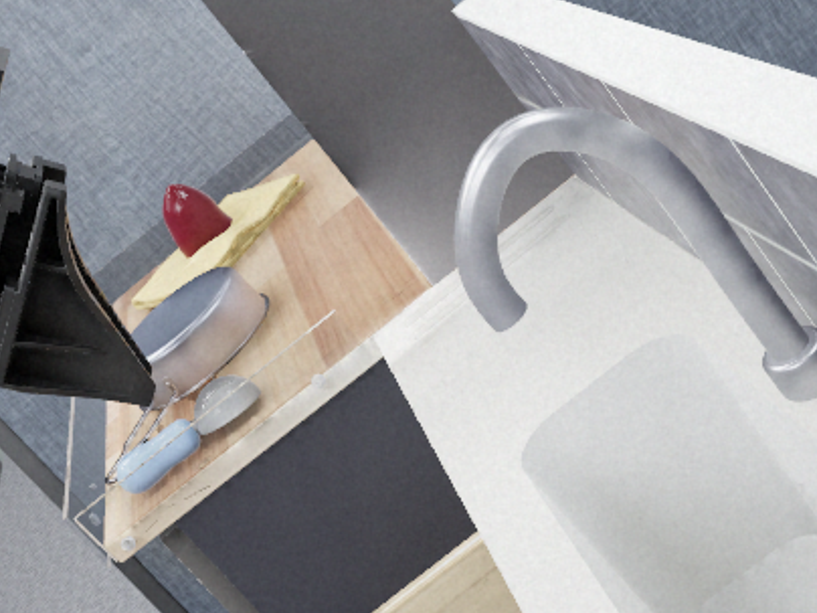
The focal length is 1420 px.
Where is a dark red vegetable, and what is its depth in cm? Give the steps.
Position in the image: (187, 217)
Edges: (169, 185), (210, 240)
Size in the image = √((210 - 169)² + (240 - 185)²) = 69 px
True size ≈ 4.6 cm
Distance from the camera = focal length · true size / size in the image = 1420 · 4.6 / 69 = 94.7 cm
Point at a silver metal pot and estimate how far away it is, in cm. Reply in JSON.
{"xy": [233, 312], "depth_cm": 78.8}
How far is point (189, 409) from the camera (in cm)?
76.6
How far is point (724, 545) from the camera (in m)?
0.524
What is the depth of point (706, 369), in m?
0.493
